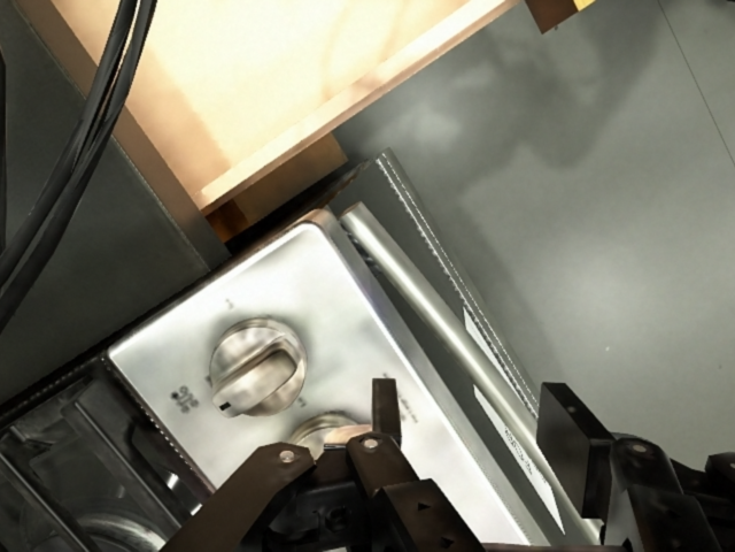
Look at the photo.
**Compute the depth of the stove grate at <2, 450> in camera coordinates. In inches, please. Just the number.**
11

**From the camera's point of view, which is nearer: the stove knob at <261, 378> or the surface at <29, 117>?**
stove knob at <261, 378>

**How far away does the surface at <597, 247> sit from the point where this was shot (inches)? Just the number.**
46

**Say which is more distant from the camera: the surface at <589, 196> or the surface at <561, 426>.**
surface at <589, 196>

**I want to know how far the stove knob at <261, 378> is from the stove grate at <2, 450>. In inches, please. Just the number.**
6

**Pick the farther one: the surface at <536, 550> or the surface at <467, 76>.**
surface at <467, 76>

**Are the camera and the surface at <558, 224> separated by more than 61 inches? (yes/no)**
no

